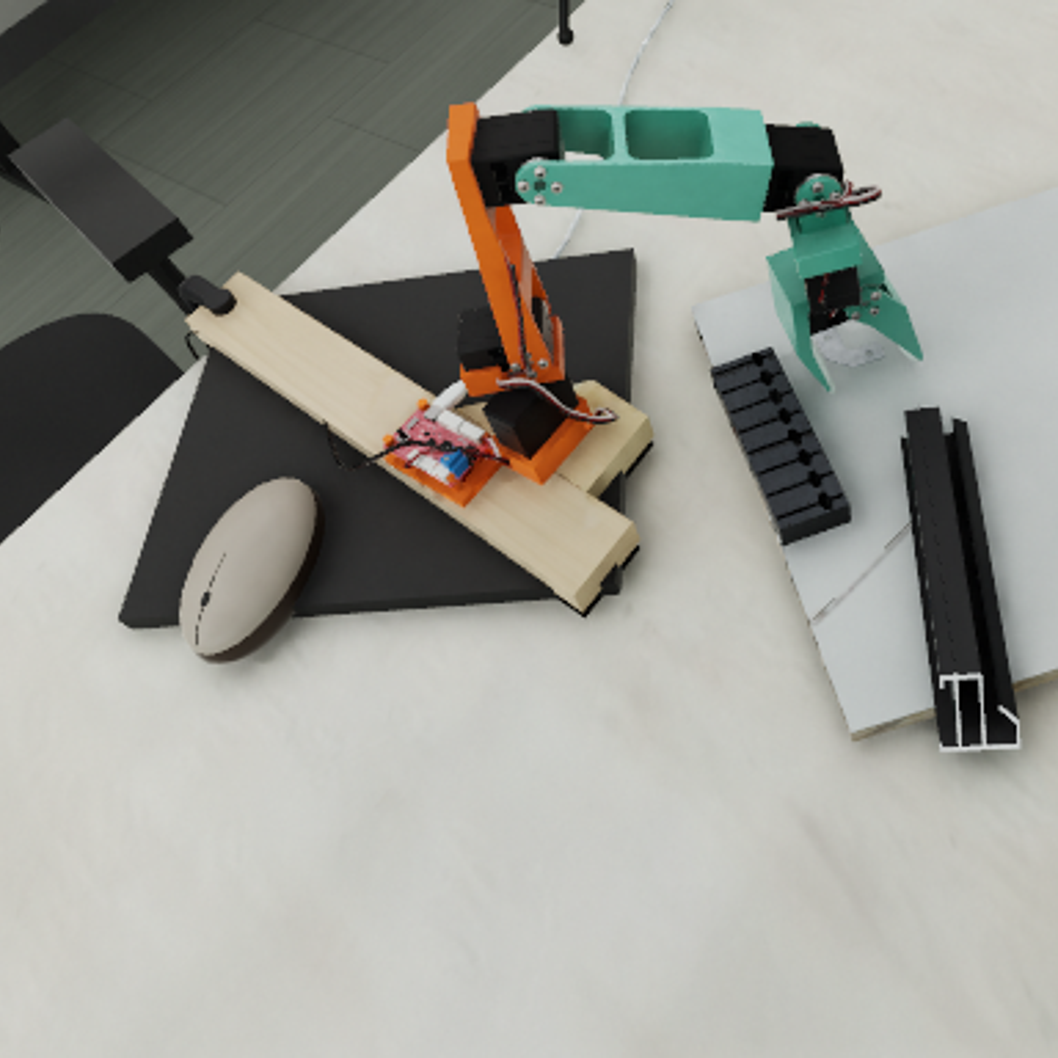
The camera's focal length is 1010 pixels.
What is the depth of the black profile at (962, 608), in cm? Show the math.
True size ≈ 17.3 cm
Opposite edges: (936, 405), (981, 749)
Size in the image = √((981 - 936)² + (749 - 405)²) = 347 px
Depth = focal length · true size / size in the image = 1010 · 17.3 / 347 = 50.4 cm
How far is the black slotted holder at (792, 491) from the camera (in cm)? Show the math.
True size ≈ 3.8 cm
Opposite edges: (746, 460), (812, 431)
Size in the image = √((812 - 746)² + (460 - 431)²) = 72 px
Depth = focal length · true size / size in the image = 1010 · 3.8 / 72 = 53.3 cm
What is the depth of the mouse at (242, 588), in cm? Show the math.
True size ≈ 11.2 cm
Opposite edges: (209, 663), (291, 479)
Size in the image = √((291 - 209)² + (663 - 479)²) = 201 px
Depth = focal length · true size / size in the image = 1010 · 11.2 / 201 = 56.3 cm
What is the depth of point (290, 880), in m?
0.494
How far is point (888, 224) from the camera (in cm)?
64.8
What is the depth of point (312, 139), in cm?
215.3
